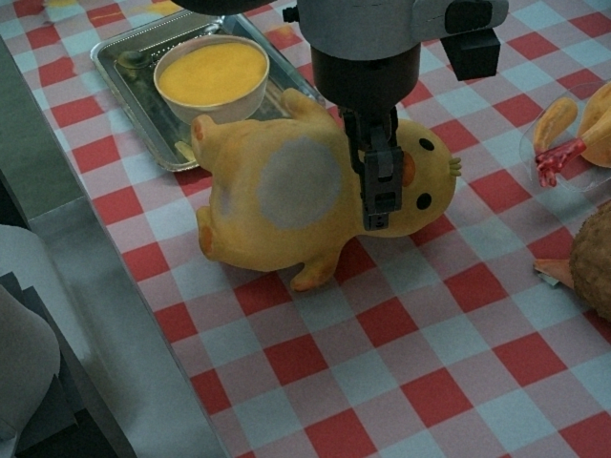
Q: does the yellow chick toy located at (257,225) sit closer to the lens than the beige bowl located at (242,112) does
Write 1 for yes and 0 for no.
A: 1
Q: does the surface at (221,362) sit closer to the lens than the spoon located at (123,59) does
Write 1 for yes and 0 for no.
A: 1
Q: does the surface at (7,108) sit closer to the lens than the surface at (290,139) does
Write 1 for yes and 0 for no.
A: 0
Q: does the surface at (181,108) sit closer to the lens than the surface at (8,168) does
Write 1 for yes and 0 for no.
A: 1
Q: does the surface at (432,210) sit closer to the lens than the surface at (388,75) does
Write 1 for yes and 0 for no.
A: 0
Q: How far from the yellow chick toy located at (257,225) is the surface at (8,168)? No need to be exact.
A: approx 145 cm
